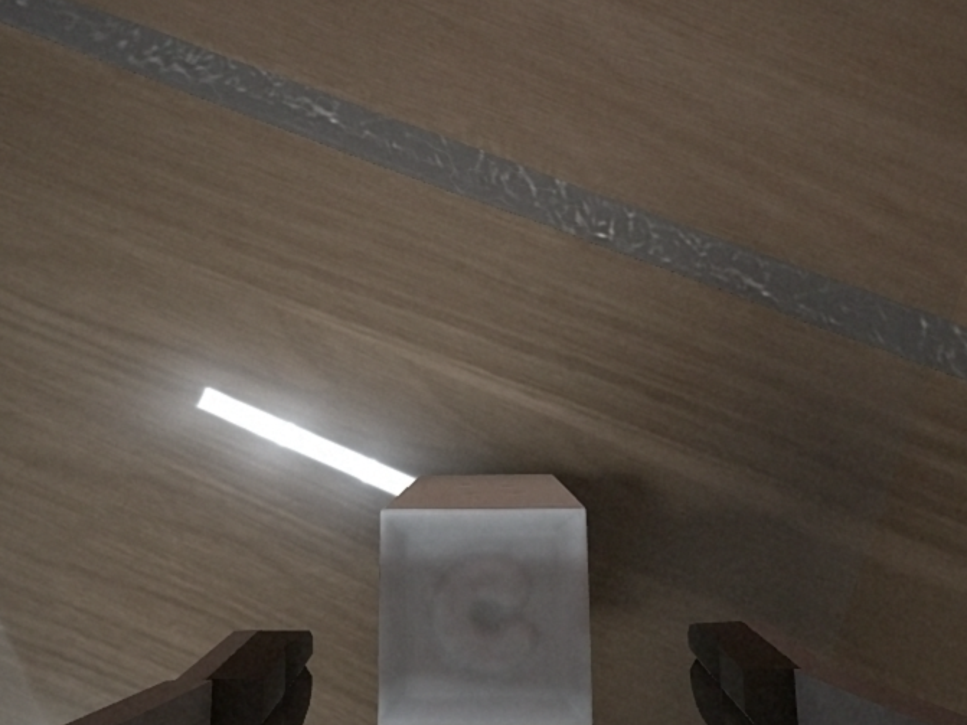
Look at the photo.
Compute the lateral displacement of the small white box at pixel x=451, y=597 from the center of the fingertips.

The side offset from the fingertips to the small white box works out to 1.2 centimetres to the left.

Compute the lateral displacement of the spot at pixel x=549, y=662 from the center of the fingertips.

The side offset from the fingertips to the spot at pixel x=549, y=662 works out to 1.2 centimetres to the right.

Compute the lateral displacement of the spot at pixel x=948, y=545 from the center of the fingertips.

The side offset from the fingertips to the spot at pixel x=948, y=545 works out to 17.2 centimetres to the right.

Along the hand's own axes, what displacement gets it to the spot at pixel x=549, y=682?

In the gripper's own frame, the offset from the fingertips to the spot at pixel x=549, y=682 is 1.2 centimetres to the right, 1.3 centimetres down and 1.3 centimetres forward.

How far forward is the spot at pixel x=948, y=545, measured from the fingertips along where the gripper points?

The approach-axis offset between the TCP and the spot at pixel x=948, y=545 is 6.3 centimetres.

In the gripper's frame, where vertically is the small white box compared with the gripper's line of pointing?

The up/down offset of the small white box from the tool axis, in the gripper's own frame, is 0.7 centimetres up.

